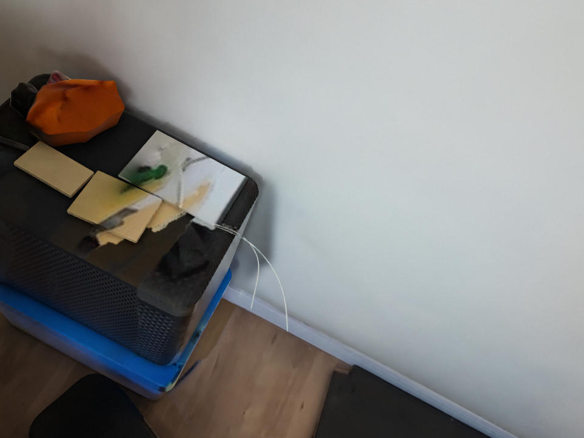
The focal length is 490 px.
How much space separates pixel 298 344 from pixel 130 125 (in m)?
0.74

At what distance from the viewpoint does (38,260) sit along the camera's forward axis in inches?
31.78

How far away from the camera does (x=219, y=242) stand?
81.5cm

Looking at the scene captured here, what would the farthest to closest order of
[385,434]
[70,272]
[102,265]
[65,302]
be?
[385,434], [65,302], [70,272], [102,265]

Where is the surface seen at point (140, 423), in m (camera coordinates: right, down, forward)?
(-0.310, 0.417, 1.005)

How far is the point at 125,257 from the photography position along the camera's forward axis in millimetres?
750

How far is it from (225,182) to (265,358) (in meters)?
0.59

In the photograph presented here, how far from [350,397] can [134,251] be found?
0.77 metres

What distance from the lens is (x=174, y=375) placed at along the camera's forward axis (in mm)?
976

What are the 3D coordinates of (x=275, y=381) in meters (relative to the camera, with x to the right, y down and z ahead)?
(-0.042, 0.415, 1.258)

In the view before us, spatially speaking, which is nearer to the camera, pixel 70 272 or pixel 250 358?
pixel 70 272

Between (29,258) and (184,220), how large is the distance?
0.868 feet

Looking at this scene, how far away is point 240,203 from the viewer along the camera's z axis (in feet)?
2.85

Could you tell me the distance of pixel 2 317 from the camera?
1148mm

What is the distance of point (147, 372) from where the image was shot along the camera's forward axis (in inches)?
37.91

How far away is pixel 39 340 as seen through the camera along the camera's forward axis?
114.5 centimetres

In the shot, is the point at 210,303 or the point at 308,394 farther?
the point at 308,394
